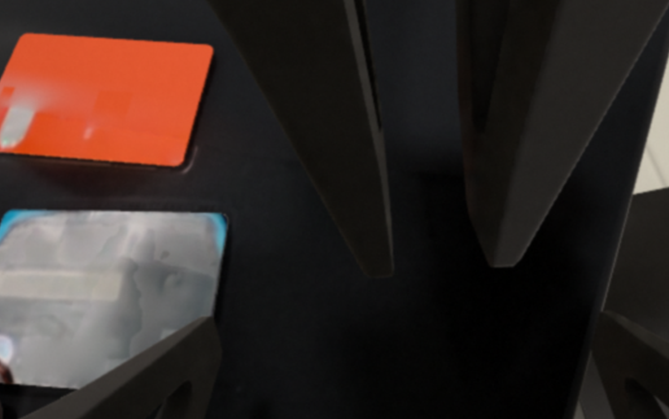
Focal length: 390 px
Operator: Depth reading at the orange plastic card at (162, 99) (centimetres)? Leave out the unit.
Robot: 16.6
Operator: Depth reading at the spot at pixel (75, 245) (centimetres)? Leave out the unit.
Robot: 15.4
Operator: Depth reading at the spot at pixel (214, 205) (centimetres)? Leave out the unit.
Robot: 14.9
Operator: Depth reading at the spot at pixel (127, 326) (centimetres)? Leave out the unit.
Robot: 14.2
